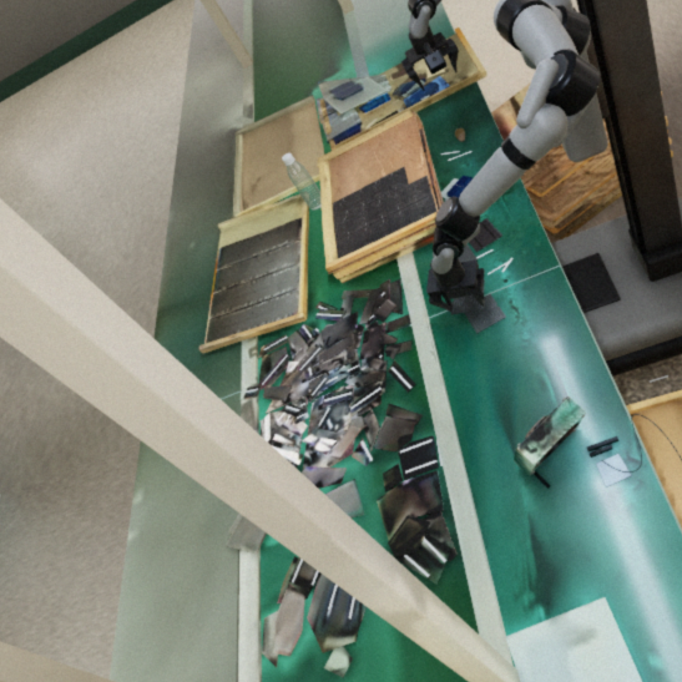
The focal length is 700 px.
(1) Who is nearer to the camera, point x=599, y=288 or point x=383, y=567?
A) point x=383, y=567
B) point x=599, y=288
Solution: A
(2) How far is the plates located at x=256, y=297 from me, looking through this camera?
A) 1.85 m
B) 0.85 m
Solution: A
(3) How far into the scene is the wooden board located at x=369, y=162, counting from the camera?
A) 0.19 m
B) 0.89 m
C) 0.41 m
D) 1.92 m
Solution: D
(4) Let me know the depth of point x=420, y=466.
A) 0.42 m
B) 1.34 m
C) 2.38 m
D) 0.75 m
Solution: B
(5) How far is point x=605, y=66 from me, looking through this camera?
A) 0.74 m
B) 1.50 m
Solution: B
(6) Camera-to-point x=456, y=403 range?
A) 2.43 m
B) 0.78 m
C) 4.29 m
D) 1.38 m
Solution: D
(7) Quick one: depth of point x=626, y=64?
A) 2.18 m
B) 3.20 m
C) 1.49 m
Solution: C
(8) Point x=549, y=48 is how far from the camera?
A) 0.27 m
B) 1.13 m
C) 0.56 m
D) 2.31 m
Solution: B
